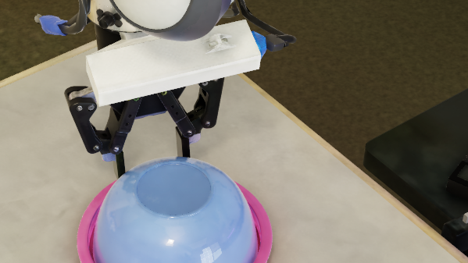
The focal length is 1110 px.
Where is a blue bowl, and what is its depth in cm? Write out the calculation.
Location: (154, 211)
Opposite edges: (94, 229), (256, 229)
Span in pixels = 256 - 94 = 162 px
Physical span ≈ 14.2 cm
Depth = focal length * physical span / span in pixels = 1110 * 14.2 / 162 = 97.3 cm
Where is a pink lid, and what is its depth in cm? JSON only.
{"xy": [85, 240], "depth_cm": 100.1}
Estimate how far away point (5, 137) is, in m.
1.124
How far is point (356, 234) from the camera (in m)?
1.021
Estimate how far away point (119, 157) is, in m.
1.006
